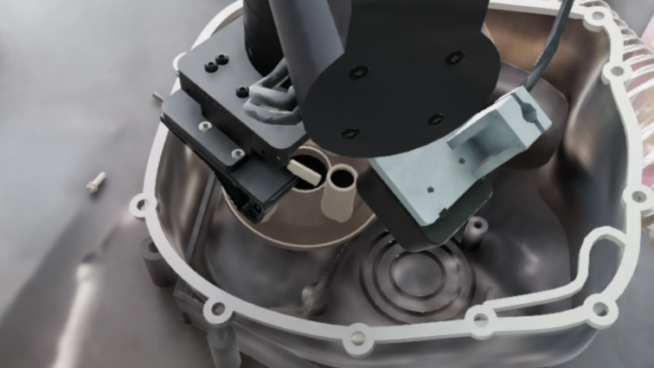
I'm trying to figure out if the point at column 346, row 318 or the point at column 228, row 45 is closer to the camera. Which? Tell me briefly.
The point at column 228, row 45, it seems.
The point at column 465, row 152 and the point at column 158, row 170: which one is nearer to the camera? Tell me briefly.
The point at column 465, row 152, I think.
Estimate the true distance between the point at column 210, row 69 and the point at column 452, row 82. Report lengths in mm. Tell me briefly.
Roughly 135 mm in a straight line.
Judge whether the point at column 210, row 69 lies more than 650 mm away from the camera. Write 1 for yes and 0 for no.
0
